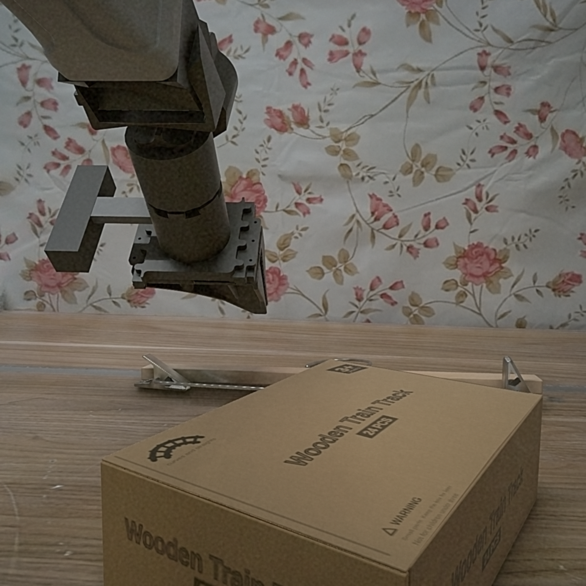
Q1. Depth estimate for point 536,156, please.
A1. 813 mm.

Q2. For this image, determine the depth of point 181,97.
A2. 344 mm.

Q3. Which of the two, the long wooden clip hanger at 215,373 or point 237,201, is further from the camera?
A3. Point 237,201.

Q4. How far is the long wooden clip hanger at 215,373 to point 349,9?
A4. 520 mm.

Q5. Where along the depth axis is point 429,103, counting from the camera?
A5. 800 mm.

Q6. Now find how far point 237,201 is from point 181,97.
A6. 477 mm.

